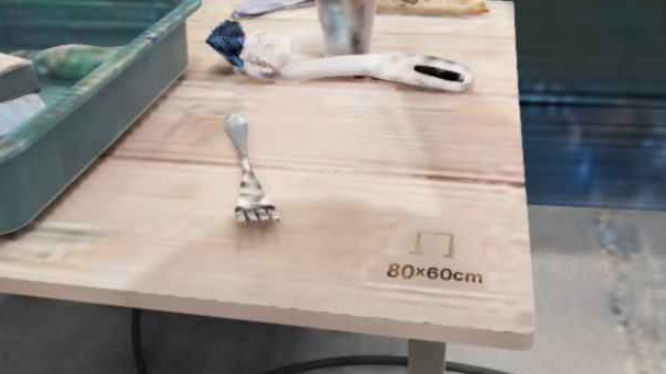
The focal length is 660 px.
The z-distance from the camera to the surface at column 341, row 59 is 637 mm.
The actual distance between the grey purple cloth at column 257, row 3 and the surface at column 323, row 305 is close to 560 mm.
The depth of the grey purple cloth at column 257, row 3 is 841 mm.
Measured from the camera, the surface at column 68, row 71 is 636 mm away.
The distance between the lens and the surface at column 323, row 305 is 376 mm.
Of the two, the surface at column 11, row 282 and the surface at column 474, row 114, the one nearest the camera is the surface at column 11, row 282.
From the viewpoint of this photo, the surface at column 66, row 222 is 459 mm away.
